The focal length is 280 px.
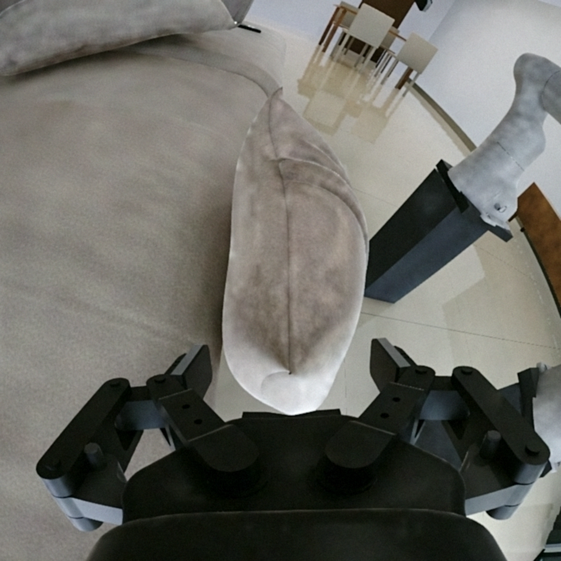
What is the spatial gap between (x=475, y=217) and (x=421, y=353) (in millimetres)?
468

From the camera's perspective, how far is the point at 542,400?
0.249 m

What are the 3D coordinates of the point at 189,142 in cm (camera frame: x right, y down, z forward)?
(-11.2, -17.0, 30.8)

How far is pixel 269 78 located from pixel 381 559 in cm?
68.1

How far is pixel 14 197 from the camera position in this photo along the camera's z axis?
17.6cm

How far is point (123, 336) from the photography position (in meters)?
0.179

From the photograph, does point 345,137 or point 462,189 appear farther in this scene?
point 345,137

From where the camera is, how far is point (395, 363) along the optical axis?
0.107m

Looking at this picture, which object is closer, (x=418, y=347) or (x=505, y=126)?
(x=505, y=126)

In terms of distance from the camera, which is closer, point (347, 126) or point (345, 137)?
point (345, 137)

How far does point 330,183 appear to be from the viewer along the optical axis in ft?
0.574

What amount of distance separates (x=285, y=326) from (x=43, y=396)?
17.1 centimetres

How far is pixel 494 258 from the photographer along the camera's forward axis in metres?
1.385

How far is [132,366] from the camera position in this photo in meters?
0.174

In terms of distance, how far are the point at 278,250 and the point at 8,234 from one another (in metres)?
0.238

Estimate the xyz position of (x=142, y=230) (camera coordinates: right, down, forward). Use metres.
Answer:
(-0.121, -0.044, 0.225)

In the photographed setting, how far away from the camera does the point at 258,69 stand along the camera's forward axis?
49.2cm

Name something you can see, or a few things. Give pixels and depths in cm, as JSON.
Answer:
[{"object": "beige pillow", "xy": [270, 325], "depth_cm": 11.5}]
